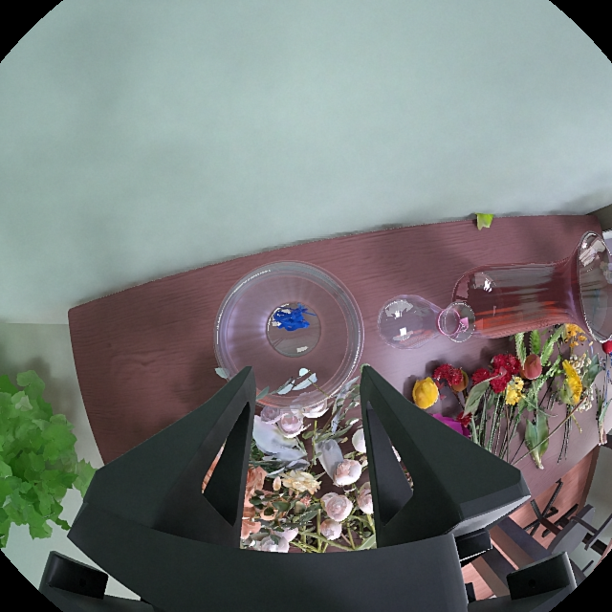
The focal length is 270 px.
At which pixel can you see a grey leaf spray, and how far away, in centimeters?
(272, 435), 20.0 centimeters

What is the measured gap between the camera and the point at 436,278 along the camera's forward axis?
13.76 inches

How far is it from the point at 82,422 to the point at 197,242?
61.4 centimetres

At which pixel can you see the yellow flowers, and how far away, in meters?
(573, 397), 0.294 meters

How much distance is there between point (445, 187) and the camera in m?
0.251

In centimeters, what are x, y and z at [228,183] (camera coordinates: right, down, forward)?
(-5.7, -9.0, 17.8)

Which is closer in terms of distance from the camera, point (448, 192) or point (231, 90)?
point (231, 90)

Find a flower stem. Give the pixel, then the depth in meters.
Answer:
[469, 402], 0.300 meters

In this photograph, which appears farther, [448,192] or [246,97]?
[448,192]

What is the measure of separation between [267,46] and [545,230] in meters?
0.564

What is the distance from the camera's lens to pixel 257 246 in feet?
1.143

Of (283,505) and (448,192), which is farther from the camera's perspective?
(448,192)

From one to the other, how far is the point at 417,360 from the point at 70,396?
763 mm

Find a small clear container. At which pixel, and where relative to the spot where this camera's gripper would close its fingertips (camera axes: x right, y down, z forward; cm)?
(411,325), offset (10.6, -1.0, 14.8)

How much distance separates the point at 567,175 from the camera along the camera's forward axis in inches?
8.10

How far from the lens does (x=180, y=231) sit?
0.238 m

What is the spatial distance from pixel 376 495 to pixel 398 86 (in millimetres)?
187

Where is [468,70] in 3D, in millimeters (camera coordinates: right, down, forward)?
(86, -125, 85)

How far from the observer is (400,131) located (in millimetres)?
147

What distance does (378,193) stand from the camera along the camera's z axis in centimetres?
25.0

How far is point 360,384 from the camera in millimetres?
109
